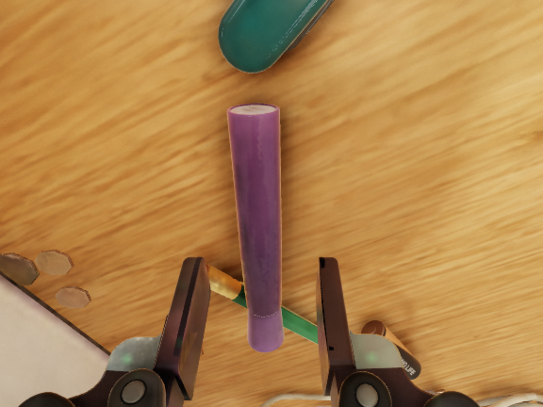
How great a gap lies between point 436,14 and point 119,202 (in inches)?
5.58

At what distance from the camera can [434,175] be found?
0.466 feet

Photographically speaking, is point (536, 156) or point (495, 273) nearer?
point (536, 156)

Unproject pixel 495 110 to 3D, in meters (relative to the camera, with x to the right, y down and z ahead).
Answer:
(0.086, -0.035, 0.127)

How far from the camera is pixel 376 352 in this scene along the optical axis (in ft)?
0.29

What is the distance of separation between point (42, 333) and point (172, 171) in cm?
11.7

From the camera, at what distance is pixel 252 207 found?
0.415 ft

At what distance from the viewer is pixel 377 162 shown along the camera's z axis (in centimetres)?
13.9

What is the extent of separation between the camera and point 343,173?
0.14 metres

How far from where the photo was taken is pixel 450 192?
0.15 metres

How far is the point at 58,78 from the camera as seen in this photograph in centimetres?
12.3

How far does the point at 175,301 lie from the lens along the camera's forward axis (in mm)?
100

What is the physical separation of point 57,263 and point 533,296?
0.819 ft

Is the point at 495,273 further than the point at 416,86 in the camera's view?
Yes

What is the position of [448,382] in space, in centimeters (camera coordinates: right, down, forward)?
(12.1, 12.3, 22.9)

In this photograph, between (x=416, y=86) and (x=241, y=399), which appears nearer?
(x=416, y=86)

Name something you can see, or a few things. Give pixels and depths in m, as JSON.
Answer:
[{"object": "purple marker", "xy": [261, 220], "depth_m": 0.129}, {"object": "white cable", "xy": [504, 403], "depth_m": 0.215}]

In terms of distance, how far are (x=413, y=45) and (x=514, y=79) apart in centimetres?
4.1
